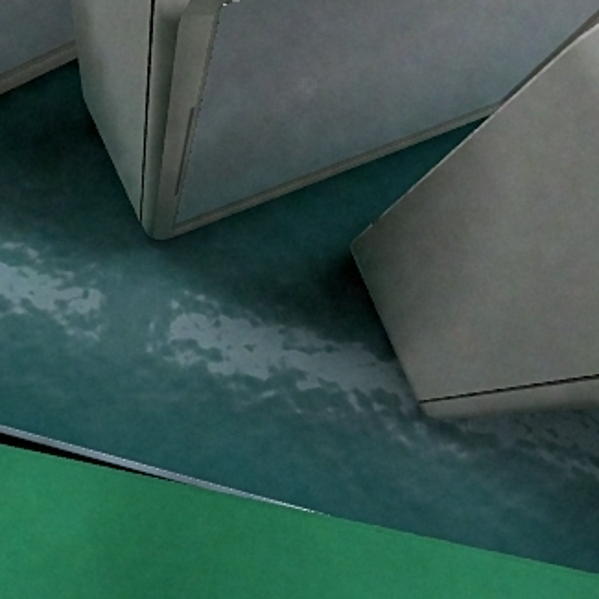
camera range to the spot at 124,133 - 0.115 m
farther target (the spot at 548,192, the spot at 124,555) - the spot at 548,192
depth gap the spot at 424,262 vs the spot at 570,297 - 0.031 m
